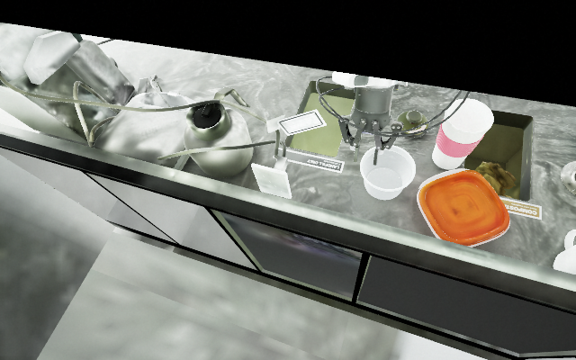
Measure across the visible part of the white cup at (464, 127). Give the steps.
Actual size ≈ 16.9 cm
Endpoints: (434, 162), (485, 105)
Size in pixels = √((485 - 434)² + (162 - 105)²) = 76 px
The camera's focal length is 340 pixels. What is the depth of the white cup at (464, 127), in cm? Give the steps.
Distance = focal length × actual size / size in pixels = 340 × 16.9 / 76 = 75.6 cm
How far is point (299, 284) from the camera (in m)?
1.463
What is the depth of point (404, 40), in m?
0.260
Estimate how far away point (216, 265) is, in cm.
165.5
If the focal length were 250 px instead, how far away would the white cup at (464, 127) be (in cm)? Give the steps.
Distance = focal length × actual size / size in pixels = 250 × 16.9 / 76 = 55.6 cm
